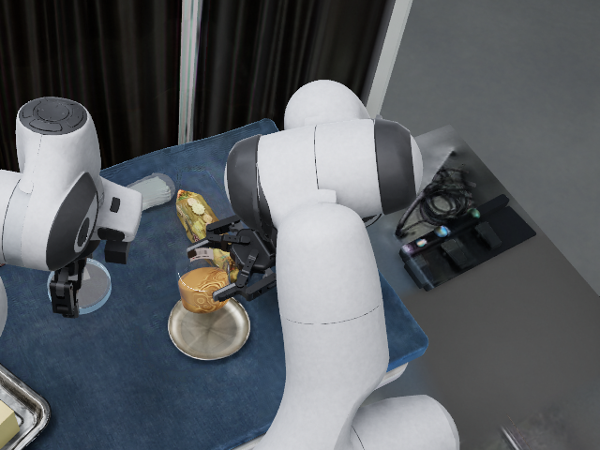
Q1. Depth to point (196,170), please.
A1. 162 cm.

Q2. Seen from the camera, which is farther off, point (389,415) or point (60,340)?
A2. Point (60,340).

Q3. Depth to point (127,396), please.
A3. 133 cm.

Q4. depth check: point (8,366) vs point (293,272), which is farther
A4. Point (8,366).

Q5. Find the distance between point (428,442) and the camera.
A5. 92 cm.

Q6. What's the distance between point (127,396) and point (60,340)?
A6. 15 cm.

